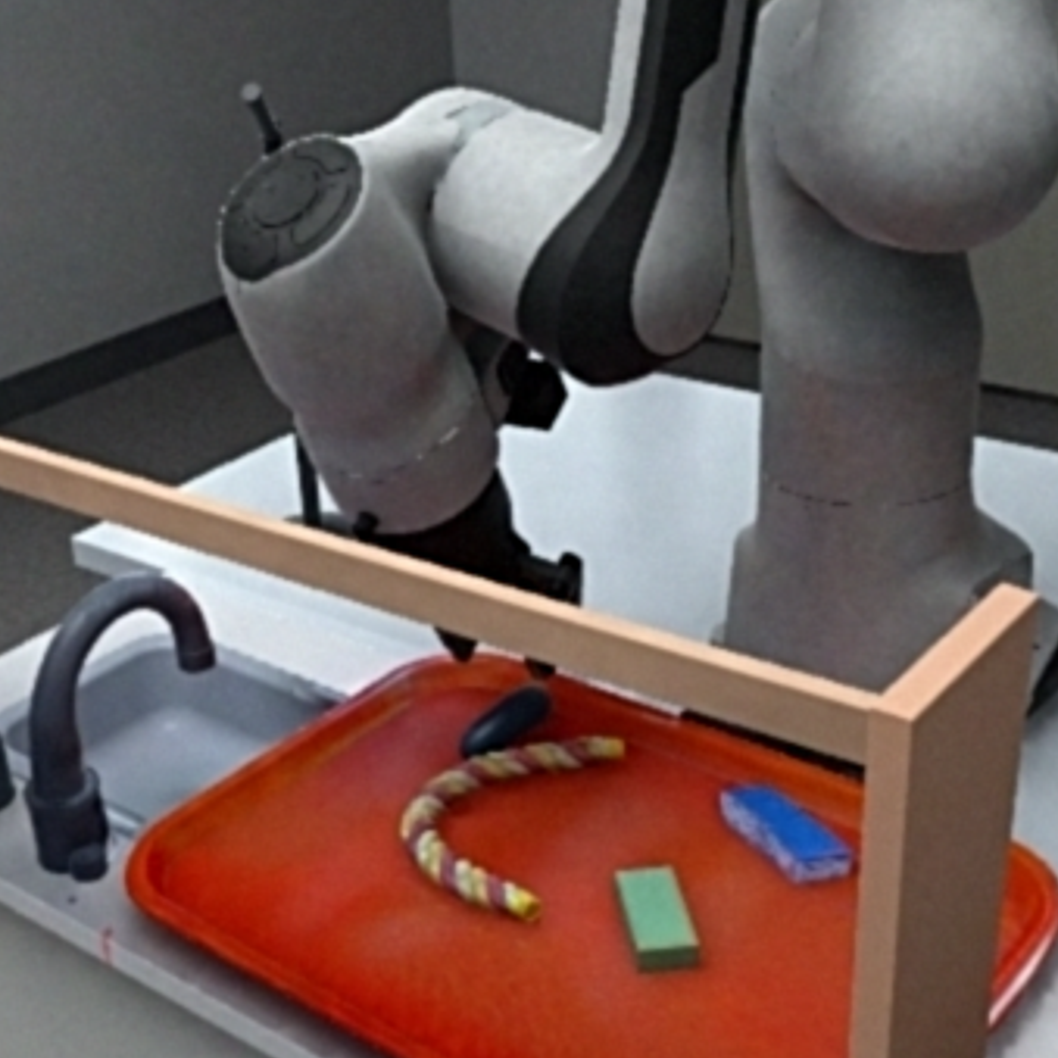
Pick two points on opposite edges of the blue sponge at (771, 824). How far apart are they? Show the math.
Real size ≈ 7.4 cm
Edge pixels: (727, 789), (836, 876)
Size in the image = √((836 - 727)² + (876 - 789)²) = 139 px
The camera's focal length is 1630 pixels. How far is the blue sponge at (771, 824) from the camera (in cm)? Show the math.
Depth = focal length · real size / size in the image = 1630 · 7.4 / 139 = 86.8 cm
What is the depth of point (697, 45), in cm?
63.8
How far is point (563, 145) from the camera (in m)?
0.686
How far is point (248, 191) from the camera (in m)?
0.688
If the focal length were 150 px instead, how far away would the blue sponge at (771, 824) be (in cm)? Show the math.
Depth = focal length · real size / size in the image = 150 · 7.4 / 139 = 8.0 cm
